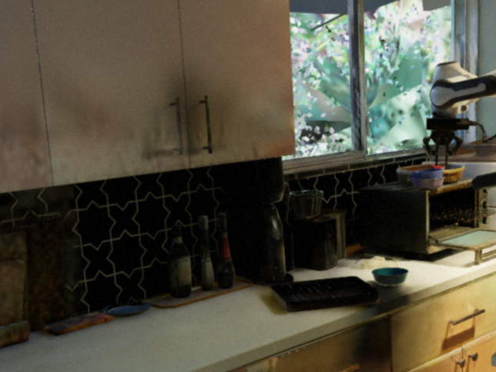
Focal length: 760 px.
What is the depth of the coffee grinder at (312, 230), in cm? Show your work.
True size ≈ 30.4 cm
Endpoints: (310, 190), (314, 270)
Apparent size = √((314 − 310)² + (270 − 190)²) = 80 px
Distance = focal length × true size ÷ apparent size = 760 × 30.4 ÷ 80 = 288.8 cm
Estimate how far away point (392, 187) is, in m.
2.845
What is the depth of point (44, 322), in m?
2.191
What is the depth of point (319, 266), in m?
2.708
